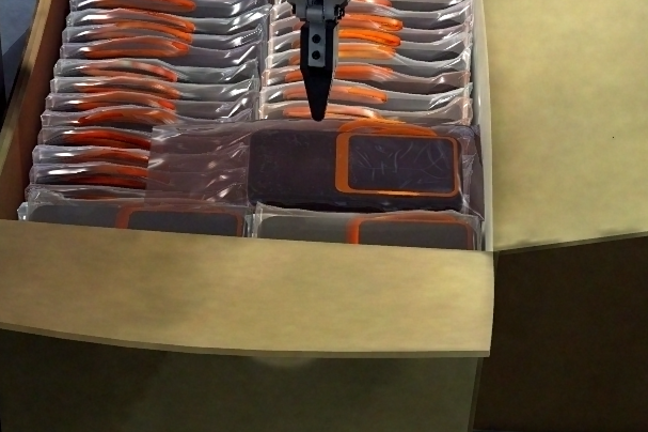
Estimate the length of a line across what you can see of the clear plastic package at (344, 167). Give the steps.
Physical size ~ 22.5 cm
Edges: (148, 161), (482, 172)
Size in the image = sqrt((482 - 148)**2 + (172 - 161)**2) = 334 px
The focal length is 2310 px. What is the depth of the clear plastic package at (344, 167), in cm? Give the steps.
Depth = focal length * physical size / size in the image = 2310 * 22.5 / 334 = 155.6 cm
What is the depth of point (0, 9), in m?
2.118
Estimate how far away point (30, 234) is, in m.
1.430
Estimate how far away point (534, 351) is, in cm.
205.5
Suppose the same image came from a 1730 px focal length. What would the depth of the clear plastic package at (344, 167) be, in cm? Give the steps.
Depth = focal length * physical size / size in the image = 1730 * 22.5 / 334 = 116.5 cm
